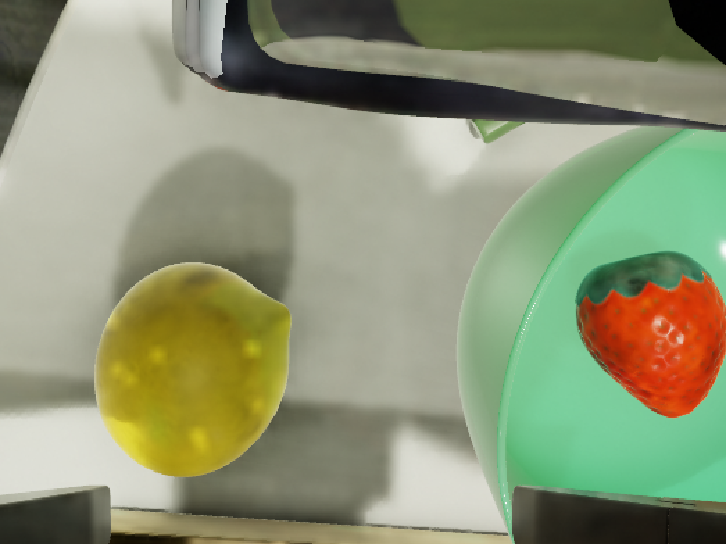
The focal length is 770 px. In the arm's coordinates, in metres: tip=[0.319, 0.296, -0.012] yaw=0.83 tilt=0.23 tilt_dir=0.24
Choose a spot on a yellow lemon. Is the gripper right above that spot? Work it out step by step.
Yellow lemon: at (160, 385)
Going straight down, the gripper lands at: (265, 394)
Gap right in the image ≈ -0.027 m
Gap up in the image ≈ 0.006 m
Image right, in the arm's axes = (cos(yaw), sin(yaw)) = (cos(0.83), sin(0.83)) = (0.675, 0.738)
Image up, in the arm's axes = (-sin(yaw), cos(yaw)) = (-0.738, 0.675)
Move = gap right · image right + gap up · image up = -0.027 · (0.675, 0.738) + 0.006 · (-0.738, 0.675) = (-0.023, -0.016) m
New position = tip + move = (0.319, 0.296) + (-0.023, -0.016) = (0.296, 0.280) m
Distance to move = √((-0.023)² + (-0.016)²) = 0.028 m
Lined up (within 0.02 m)? 0.028 ≥ 0.02, so no
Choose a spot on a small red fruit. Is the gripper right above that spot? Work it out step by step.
Small red fruit: at (672, 354)
Going straight down, the gripper lands at: (265, 394)
Gap right in the image ≈ 0.120 m
Gap up in the image ≈ 0.002 m
Image right, in the arm's axes = (cos(yaw), sin(yaw)) = (cos(0.83), sin(0.83)) = (0.675, 0.738)
Image up, in the arm's axes = (-sin(yaw), cos(yaw)) = (-0.738, 0.675)
Move = gap right · image right + gap up · image up = 0.120 · (0.675, 0.738) + 0.002 · (-0.738, 0.675) = (0.080, 0.090) m
New position = tip + move = (0.319, 0.296) + (0.080, 0.090) = (0.399, 0.386) m
Distance to move = √(0.080² + 0.090²) = 0.120 m
Lined up (within 0.02 m)? 0.120 ≥ 0.02, so no
